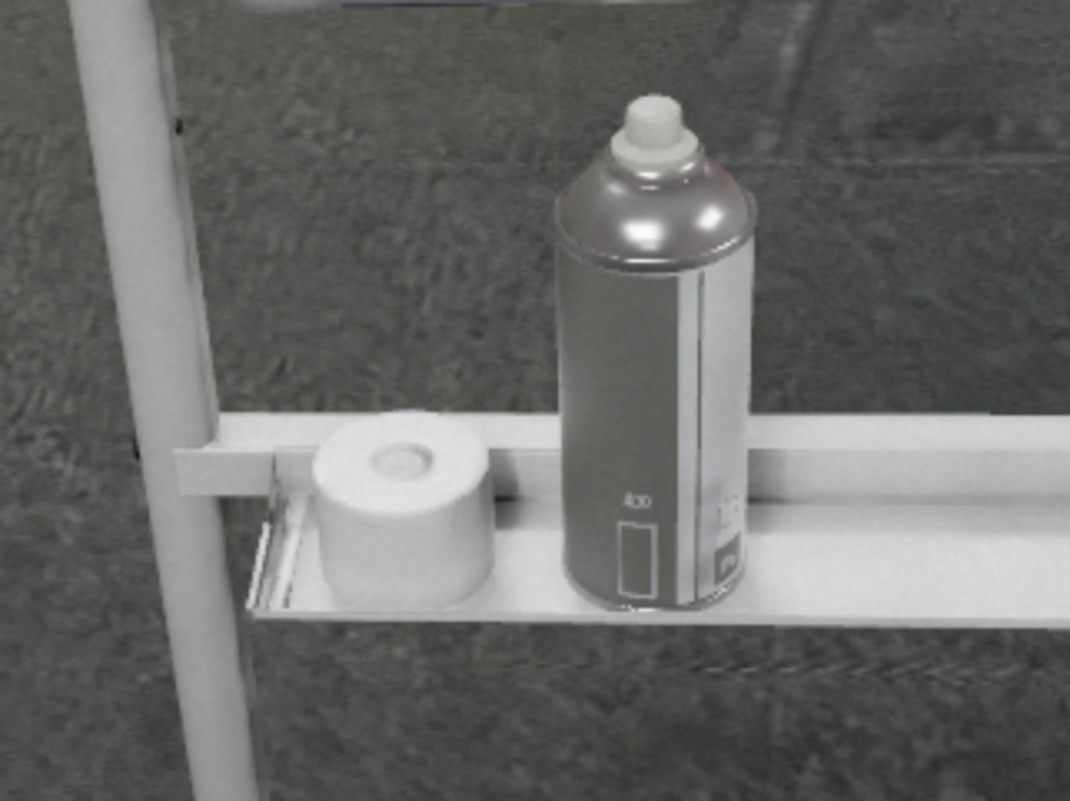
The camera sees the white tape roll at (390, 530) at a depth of 83 centimetres.
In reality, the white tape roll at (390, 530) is 6 centimetres wide.
